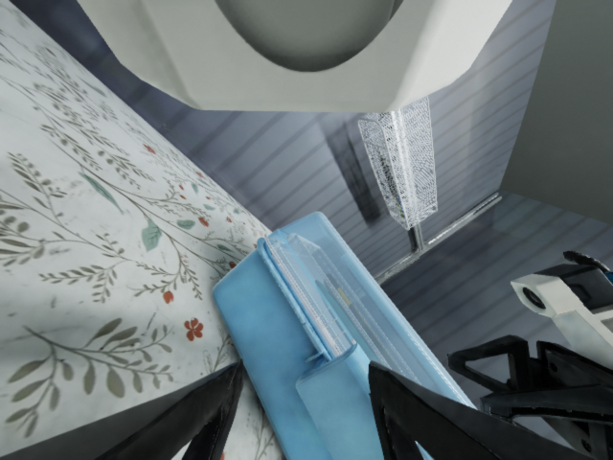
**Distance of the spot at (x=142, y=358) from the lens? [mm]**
103 millimetres.

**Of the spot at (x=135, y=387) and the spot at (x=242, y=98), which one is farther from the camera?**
The spot at (x=135, y=387).

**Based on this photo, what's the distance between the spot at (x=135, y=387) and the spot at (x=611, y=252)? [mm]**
1224 millimetres.

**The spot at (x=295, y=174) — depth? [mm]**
502 millimetres.

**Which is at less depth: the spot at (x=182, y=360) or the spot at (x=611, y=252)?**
The spot at (x=182, y=360).

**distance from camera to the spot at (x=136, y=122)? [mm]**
271 millimetres.

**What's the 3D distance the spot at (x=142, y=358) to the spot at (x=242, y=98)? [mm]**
150 millimetres.

